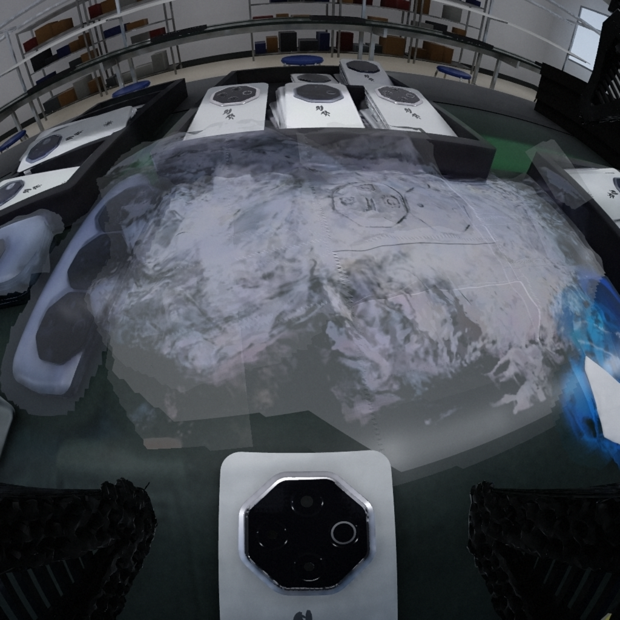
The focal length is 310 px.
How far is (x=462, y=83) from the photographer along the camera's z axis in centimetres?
70.7

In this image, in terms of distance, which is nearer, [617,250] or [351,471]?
[351,471]

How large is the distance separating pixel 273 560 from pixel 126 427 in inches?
3.72

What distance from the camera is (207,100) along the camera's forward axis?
11.14 inches

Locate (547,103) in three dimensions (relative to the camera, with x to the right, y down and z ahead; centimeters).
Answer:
(67.0, -58.3, 54.8)

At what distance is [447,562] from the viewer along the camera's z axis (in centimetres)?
9.5

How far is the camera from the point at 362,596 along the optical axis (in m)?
0.088

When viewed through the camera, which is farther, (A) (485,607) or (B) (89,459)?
(B) (89,459)

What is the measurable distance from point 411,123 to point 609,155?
2.155ft

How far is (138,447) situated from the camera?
12.4 cm

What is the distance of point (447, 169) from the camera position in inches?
9.06

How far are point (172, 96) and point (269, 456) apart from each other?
0.581 m

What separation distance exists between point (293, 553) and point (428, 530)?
0.059 metres

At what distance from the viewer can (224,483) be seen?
0.116 meters

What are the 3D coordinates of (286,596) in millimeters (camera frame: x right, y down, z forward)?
(-10, 118, 88)

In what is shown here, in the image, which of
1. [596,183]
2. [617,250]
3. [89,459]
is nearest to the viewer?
[89,459]

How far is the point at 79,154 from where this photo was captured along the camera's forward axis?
10.21 inches
